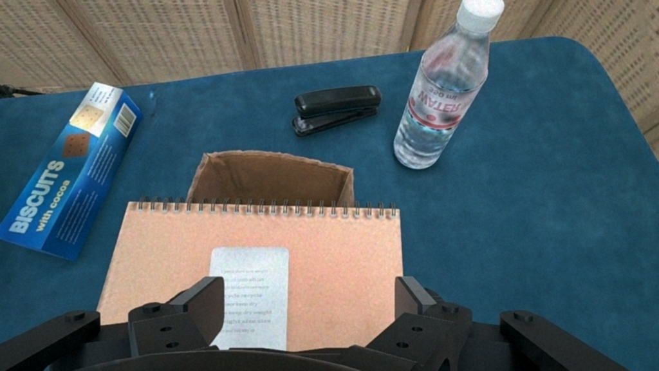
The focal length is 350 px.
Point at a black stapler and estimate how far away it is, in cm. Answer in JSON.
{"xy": [347, 100], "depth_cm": 44.7}
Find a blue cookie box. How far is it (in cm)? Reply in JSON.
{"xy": [102, 118], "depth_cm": 42.8}
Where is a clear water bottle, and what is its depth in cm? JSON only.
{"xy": [458, 51], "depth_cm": 29.1}
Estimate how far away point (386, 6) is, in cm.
102.2
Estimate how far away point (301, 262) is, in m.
0.258
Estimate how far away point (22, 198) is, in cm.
38.2
